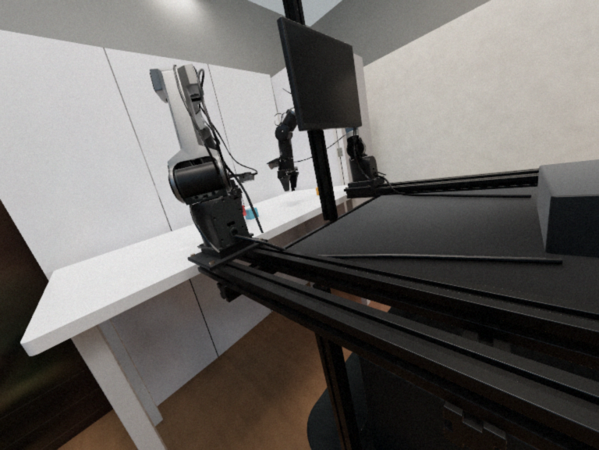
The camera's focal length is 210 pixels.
Query: What's the camera's distance to point (595,237)? Reply in plain English.
Result: Maybe 8.8in.
Query: Point (94,81) — depth? Reply in plain English.
Result: Roughly 30.6in from the viewpoint.
Query: Guess how far point (422,56) is from the lens. Reply in plain English.
Result: The depth is 53.0in.
Query: What's the range from the camera to point (431,133)? Reply in plain English.
Result: I'd estimate 56.9in.
